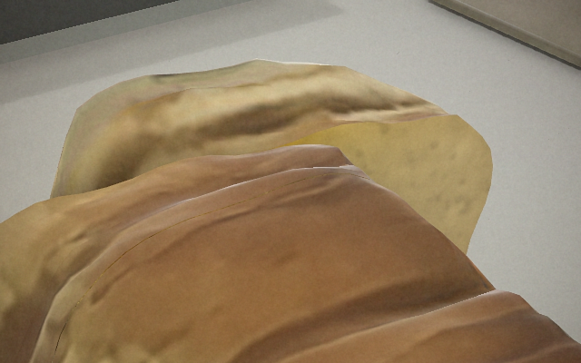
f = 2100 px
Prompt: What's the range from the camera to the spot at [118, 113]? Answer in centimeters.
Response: 50.2

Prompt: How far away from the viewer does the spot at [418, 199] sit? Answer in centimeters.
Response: 53.4

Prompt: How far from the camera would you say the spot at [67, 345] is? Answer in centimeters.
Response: 44.3

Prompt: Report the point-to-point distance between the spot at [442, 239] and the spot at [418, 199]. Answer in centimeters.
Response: 8.4

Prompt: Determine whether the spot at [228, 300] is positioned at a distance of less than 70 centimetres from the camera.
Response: Yes

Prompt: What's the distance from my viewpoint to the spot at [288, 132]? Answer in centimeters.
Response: 51.3

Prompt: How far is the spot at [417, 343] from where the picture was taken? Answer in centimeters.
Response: 41.0

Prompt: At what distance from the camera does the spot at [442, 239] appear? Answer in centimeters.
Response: 45.0

